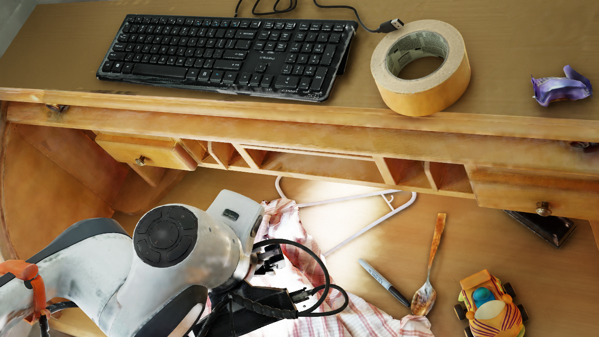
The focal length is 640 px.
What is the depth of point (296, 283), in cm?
116.7
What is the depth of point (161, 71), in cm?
101.6
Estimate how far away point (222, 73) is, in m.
0.959
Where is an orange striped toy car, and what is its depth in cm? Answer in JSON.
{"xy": [499, 314], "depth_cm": 100.0}
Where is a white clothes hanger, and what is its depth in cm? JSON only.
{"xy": [396, 210], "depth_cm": 122.3}
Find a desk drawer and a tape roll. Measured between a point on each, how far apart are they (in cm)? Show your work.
Desk drawer: at (526, 200), depth: about 93.3 cm
Tape roll: at (383, 68), depth: about 80.2 cm
Gap across the image: about 28.3 cm
Depth gap = 93.3 - 80.2 = 13.1 cm
Total distance = sqrt(gap across the image^2 + depth gap^2) = sqrt(28.3^2 + 13.1^2) = 31.2 cm
